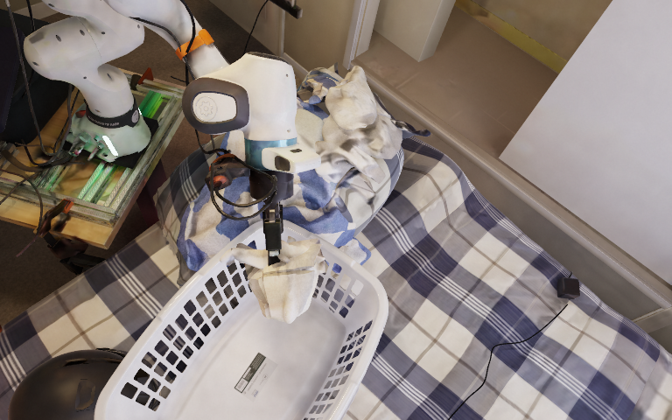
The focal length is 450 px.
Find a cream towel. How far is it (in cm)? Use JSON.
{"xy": [353, 143], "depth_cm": 109.7}
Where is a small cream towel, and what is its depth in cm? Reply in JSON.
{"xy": [298, 274], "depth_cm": 78.0}
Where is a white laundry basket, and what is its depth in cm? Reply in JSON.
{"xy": [241, 374], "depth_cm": 113.7}
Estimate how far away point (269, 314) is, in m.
0.81
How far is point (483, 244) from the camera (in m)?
1.40
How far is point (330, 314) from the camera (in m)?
1.24
